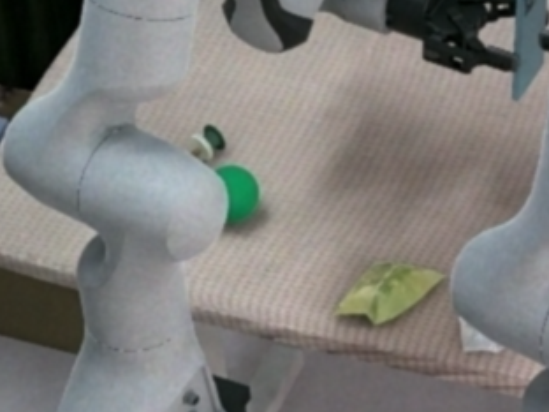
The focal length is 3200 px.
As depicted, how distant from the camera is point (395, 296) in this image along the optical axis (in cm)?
350.9

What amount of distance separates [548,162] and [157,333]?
558mm

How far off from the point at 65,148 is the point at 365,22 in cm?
51.7

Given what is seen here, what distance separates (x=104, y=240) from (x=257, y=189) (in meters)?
0.462

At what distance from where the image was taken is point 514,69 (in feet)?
11.466

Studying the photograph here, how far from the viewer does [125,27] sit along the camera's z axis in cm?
308.7

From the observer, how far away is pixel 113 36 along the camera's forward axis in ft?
10.153

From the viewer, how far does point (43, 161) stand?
10.464 feet

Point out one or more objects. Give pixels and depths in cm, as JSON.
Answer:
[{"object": "light blue smartphone", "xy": [528, 32], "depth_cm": 349.1}, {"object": "yellow green packet", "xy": [402, 280], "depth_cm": 351.6}]

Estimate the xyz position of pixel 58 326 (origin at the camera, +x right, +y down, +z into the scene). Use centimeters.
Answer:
(-30.2, 16.9, 450.5)

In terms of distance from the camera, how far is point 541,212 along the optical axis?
2933 millimetres

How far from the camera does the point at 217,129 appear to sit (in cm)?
371.9

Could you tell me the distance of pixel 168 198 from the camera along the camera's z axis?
3.122m

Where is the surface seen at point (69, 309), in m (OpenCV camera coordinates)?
(-0.285, 0.143, 4.469)

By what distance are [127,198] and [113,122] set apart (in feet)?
0.307
